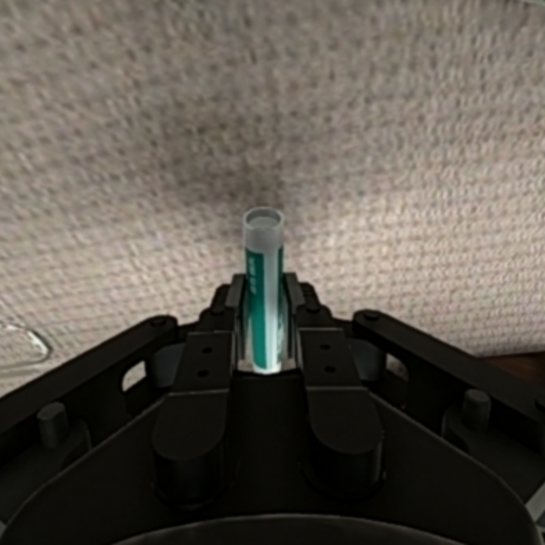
Input: Could you figure out which of point 237,22 and point 337,141 is farther away?
Output: My answer is point 337,141.
Input: Tell me the distance from the viewpoint to point 342,312. Answer in inches.
Output: It's about 9.1 inches away.
Input: Compute the depth of point 68,334 in camera coordinates. Answer in inches.
Output: It's about 9.3 inches away.
Input: What's the depth to point 110,109? Answer in inches.
Output: Point 110,109 sits about 5.2 inches away.
Input: How far back from the lens is point 510,278? Answer in inches.
Output: Roughly 8.4 inches from the viewpoint.
Input: How far would I have to move to get from point 498,416 to point 510,278 in a straight line? Answer in inches.
Output: Around 6.7 inches, point to point.
Input: i need the depth for point 498,416
Answer in inches.
Output: Close to 3.1 inches.
Input: Determine the distance from point 237,22 to point 68,334. Answer in inches.
Output: The distance is about 8.6 inches.
